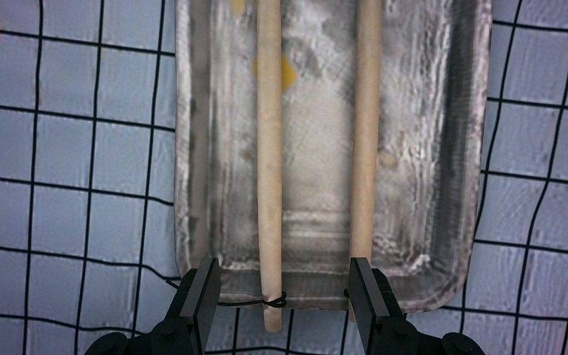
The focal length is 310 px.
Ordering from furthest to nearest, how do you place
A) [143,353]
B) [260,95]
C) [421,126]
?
[421,126] > [260,95] > [143,353]

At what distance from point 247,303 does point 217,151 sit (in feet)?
0.317

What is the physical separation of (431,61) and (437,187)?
3.21 inches

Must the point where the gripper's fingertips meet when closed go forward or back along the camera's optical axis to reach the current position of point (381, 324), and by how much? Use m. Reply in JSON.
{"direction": "back", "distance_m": 0.036}

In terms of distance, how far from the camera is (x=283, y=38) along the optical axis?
0.643 ft

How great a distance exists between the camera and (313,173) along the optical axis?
0.204 metres

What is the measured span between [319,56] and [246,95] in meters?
0.053

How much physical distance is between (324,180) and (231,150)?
6.4 cm

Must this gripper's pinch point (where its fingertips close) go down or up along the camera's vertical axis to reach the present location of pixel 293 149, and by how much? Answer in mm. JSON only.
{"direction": "up", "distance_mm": 66}

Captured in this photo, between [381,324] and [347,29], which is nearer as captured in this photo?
[381,324]

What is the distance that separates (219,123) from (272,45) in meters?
0.059

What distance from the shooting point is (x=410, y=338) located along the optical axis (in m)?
0.104

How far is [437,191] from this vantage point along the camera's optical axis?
205mm

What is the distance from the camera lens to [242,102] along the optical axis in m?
0.199

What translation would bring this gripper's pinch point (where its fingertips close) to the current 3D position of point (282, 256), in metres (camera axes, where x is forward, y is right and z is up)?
(0.058, -0.001, -0.007)

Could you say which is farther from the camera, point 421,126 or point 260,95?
point 421,126

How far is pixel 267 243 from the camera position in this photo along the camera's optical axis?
0.180m

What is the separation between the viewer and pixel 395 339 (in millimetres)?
104

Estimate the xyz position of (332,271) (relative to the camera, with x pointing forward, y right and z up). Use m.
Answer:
(0.210, 0.033, -0.064)

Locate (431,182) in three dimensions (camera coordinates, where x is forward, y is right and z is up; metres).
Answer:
(0.205, 0.098, -0.003)

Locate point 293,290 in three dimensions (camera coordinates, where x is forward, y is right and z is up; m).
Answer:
(0.199, 0.006, -0.073)

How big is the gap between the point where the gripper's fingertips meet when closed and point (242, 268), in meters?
0.067

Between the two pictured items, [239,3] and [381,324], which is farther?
[239,3]

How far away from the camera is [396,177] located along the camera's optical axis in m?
0.204

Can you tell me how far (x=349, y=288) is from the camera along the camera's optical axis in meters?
0.152

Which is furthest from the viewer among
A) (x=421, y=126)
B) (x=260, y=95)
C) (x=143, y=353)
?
(x=421, y=126)

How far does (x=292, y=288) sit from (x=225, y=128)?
112 mm
